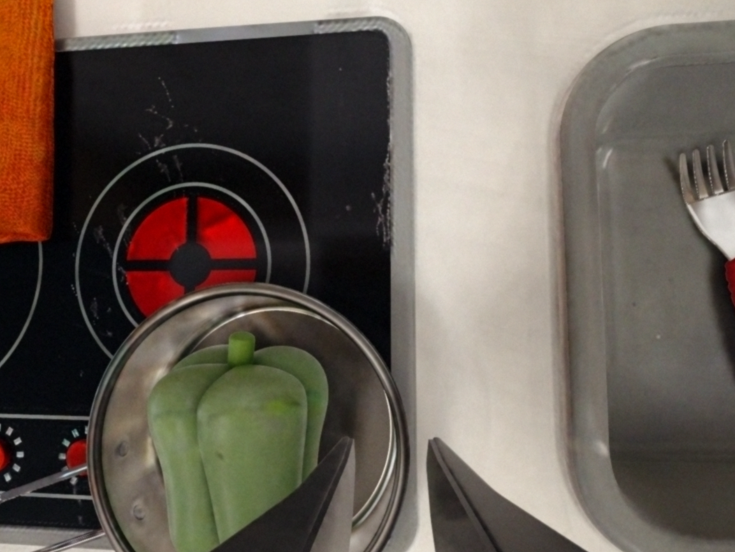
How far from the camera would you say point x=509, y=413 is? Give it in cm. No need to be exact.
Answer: approximately 15 centimetres
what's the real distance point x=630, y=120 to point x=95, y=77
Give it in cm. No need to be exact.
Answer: approximately 22 centimetres
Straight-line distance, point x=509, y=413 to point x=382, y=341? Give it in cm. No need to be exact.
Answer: approximately 5 centimetres
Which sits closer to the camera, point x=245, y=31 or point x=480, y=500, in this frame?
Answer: point x=480, y=500
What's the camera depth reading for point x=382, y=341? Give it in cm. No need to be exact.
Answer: approximately 16 centimetres
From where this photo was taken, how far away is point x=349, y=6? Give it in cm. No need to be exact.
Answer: approximately 17 centimetres
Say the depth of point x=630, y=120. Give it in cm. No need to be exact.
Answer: approximately 19 centimetres
